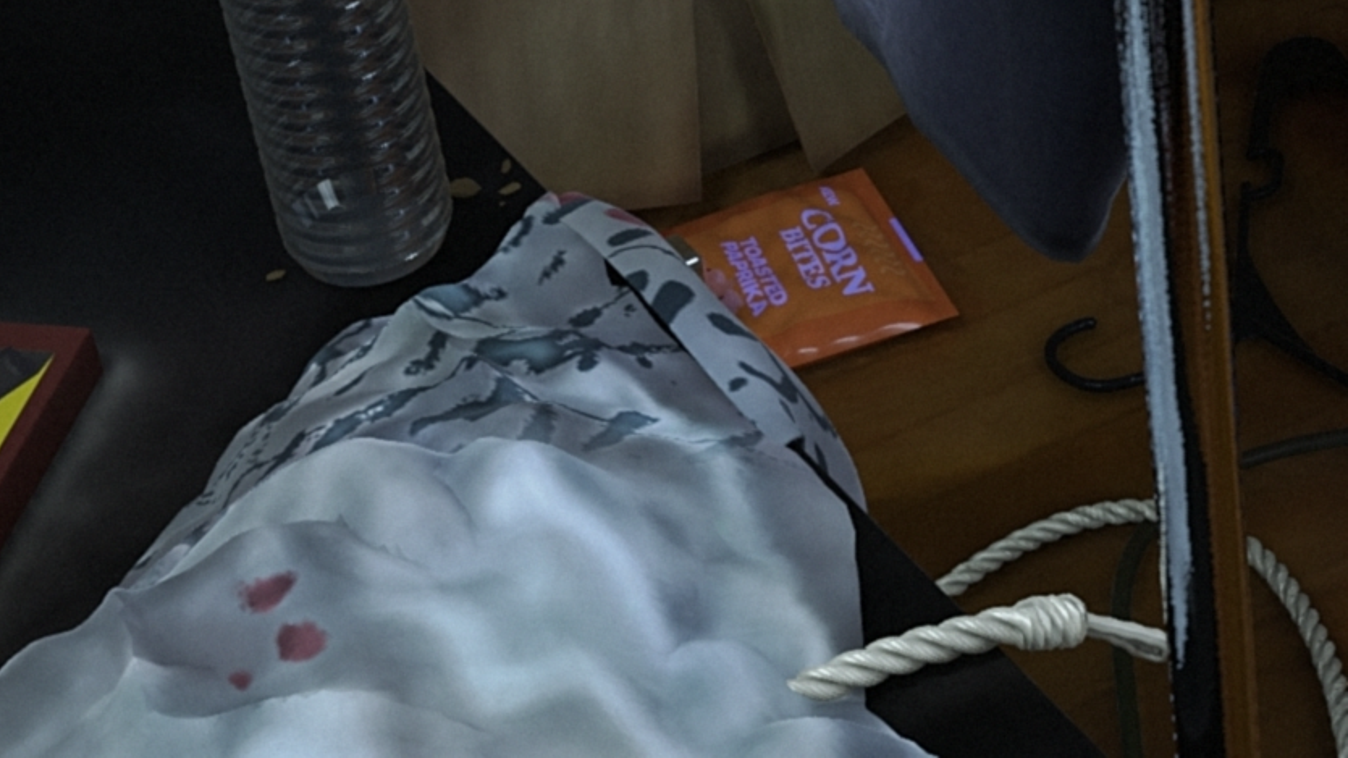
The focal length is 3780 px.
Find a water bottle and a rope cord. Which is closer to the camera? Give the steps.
Water bottle: at (324, 75), depth ≈ 123.4 cm
Rope cord: at (1041, 623), depth ≈ 109.7 cm
Compare the depths: 109.7 < 123.4
Answer: rope cord
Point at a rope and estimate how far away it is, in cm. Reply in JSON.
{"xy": [1012, 551], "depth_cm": 178.4}
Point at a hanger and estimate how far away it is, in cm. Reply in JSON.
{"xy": [1285, 67], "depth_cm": 205.5}
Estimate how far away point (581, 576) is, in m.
1.080
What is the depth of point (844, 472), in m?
1.272
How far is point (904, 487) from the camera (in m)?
1.843
